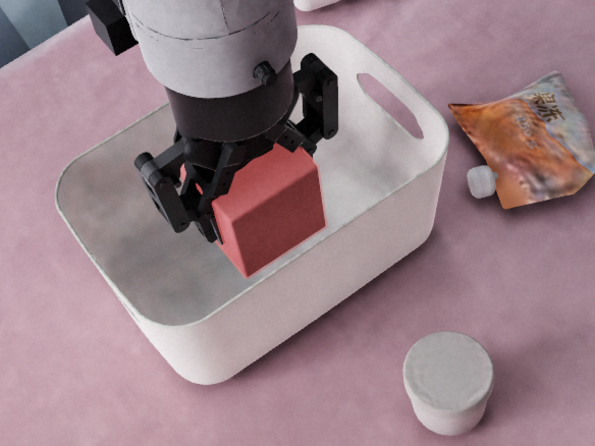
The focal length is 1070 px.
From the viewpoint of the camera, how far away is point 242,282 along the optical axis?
0.773m

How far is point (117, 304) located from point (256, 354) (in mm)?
120

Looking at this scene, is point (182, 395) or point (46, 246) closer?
point (182, 395)

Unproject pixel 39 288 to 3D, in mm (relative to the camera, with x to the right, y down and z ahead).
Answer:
(-191, 49, 792)

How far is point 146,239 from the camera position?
0.801 metres

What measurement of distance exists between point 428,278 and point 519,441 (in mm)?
135

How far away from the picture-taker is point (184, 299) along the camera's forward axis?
0.770 m

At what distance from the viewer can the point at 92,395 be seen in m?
0.737

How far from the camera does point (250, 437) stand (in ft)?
2.322

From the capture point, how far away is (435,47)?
34.91 inches

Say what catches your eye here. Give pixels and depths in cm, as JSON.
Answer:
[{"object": "orange pouch", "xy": [524, 132], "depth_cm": 78.5}]

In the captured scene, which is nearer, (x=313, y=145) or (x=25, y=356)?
(x=313, y=145)

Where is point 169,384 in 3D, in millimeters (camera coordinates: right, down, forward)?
(-88, 111, 736)

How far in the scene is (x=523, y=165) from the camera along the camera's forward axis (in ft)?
2.556

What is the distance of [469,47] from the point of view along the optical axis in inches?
34.76

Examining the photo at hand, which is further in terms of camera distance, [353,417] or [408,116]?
[408,116]

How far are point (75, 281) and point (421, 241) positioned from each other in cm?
25.6

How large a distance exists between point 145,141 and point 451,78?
267 millimetres
